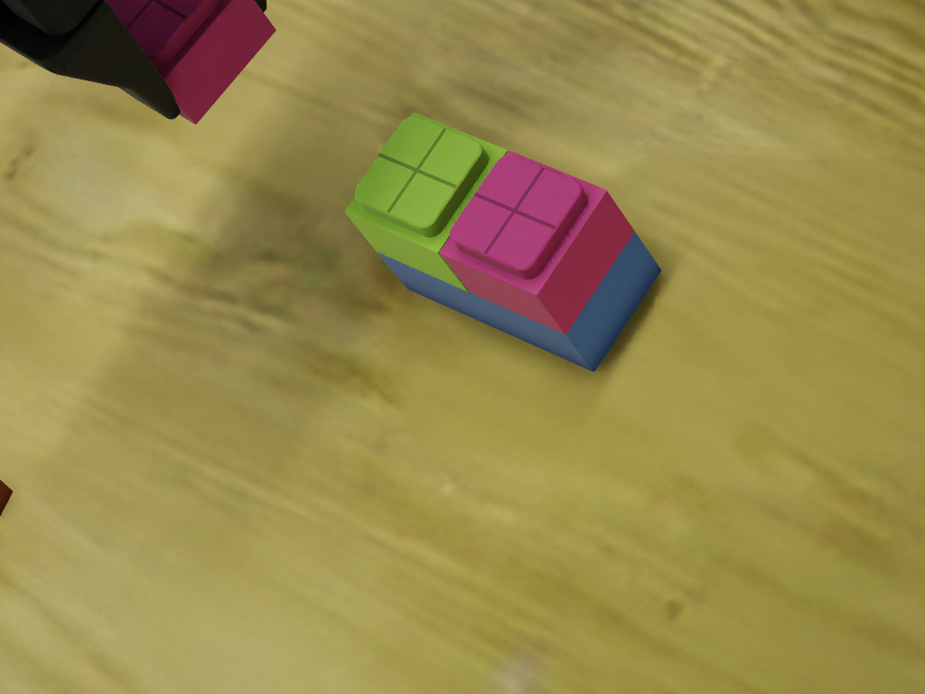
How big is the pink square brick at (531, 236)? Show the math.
True span ≈ 3.8 cm
Opposite edges: (472, 197), (600, 282)
Apparent span = sqrt((600 - 472)^2 + (282 - 197)^2) = 154 px
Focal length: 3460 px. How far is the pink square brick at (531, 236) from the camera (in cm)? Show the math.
Depth = focal length * true span / apparent span = 3460 * 3.8 / 154 = 85.4 cm
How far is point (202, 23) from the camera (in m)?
0.851
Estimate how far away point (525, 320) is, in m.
0.855
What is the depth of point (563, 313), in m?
0.841
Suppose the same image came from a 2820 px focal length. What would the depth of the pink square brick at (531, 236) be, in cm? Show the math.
Depth = focal length * true span / apparent span = 2820 * 3.8 / 154 = 69.6 cm
